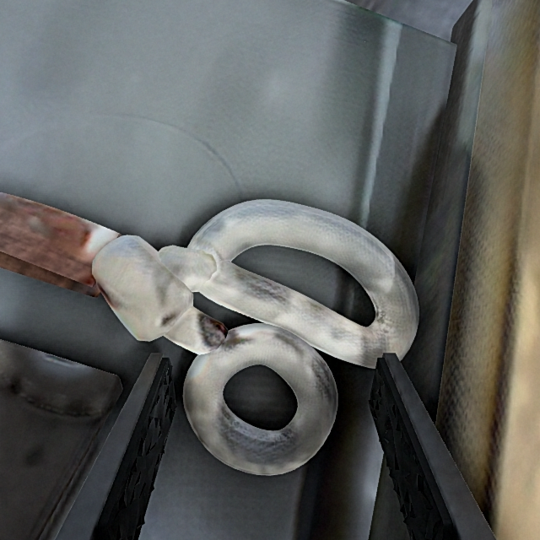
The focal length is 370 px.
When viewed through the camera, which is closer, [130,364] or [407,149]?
[130,364]

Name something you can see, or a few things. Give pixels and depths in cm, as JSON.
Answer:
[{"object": "off-white looped handle", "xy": [159, 286], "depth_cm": 11.2}]

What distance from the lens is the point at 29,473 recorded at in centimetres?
11.8

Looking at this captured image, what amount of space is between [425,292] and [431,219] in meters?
0.030

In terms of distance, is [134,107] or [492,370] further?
[134,107]

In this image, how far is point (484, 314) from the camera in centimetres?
10.1

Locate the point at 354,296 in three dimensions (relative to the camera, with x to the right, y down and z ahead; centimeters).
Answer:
(3.3, 1.0, 14.1)

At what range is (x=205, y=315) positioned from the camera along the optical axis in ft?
0.399

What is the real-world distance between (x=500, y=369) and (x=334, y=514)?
0.266 ft

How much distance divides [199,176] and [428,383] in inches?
4.27

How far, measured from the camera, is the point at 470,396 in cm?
10.0

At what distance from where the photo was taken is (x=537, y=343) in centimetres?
9.1

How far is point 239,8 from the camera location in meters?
0.151

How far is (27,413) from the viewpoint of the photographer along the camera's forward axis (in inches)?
4.66

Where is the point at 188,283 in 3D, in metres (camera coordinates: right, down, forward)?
(-0.027, 0.005, 0.120)

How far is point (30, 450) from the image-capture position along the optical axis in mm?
118

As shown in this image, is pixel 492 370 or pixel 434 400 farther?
pixel 434 400

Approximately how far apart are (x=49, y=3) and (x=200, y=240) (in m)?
0.115
